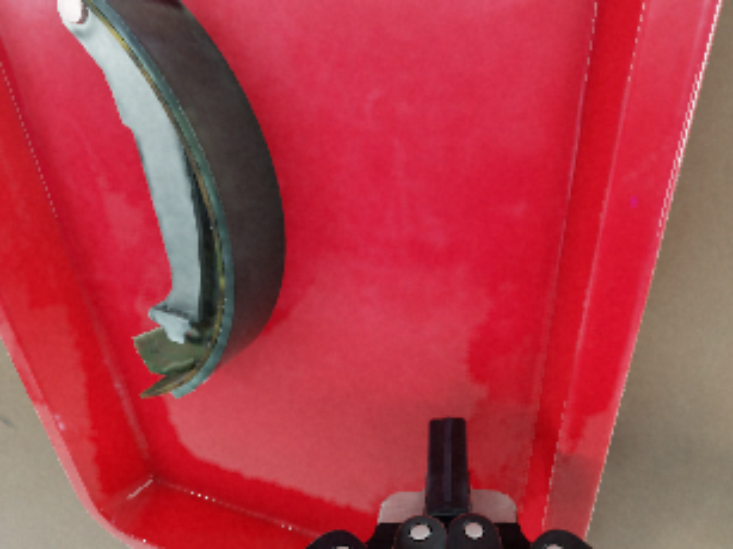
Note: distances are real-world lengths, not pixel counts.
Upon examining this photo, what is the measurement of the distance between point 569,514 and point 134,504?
0.26 m

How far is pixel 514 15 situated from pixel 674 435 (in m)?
0.14

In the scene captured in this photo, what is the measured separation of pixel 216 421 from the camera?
26.1 centimetres

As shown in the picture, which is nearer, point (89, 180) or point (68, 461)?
point (89, 180)

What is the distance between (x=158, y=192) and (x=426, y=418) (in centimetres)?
12.9

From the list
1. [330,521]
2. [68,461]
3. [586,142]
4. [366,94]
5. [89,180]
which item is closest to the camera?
[586,142]

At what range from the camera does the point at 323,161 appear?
173 mm

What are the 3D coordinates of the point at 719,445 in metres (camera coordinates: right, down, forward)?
(0.121, 0.058, 0.148)

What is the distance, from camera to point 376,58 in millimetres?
151

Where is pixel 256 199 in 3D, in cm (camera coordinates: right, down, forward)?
(-3.5, -2.4, 17.4)

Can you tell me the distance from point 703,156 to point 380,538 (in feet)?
0.42

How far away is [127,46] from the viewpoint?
5.98 inches

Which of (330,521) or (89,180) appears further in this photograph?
(330,521)

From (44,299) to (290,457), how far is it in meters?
0.13

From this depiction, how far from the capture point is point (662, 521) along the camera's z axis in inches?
6.68

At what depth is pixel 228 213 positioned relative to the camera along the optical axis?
16.3 cm

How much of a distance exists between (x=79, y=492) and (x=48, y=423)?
0.164 feet

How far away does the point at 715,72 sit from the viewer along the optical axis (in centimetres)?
11.5

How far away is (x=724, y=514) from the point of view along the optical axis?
0.514ft

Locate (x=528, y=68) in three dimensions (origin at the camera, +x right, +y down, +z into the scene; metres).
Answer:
(0.045, -0.055, 0.132)

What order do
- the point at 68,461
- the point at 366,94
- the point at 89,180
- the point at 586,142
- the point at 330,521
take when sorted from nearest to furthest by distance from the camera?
the point at 586,142
the point at 366,94
the point at 89,180
the point at 330,521
the point at 68,461

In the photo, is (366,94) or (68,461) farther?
(68,461)

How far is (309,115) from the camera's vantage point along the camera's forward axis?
16.9cm
